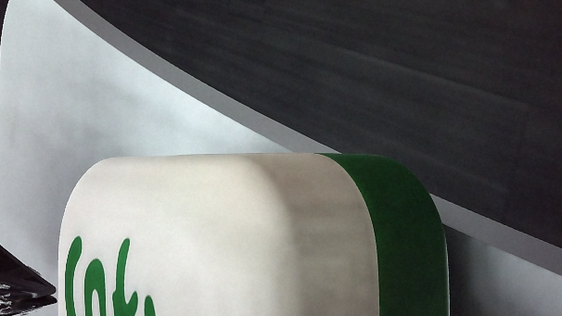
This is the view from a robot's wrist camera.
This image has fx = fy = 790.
Judging by eye, the spot at (284, 118) is 1.42m from the camera.
The distance of the spot at (232, 185) from the spot at (415, 50) is about 1.02m.
Seen from the camera, of the spot at (287, 212) and the spot at (415, 50) the further one is the spot at (415, 50).
In this image, the depth of the spot at (422, 85) is roughly 1.12m.
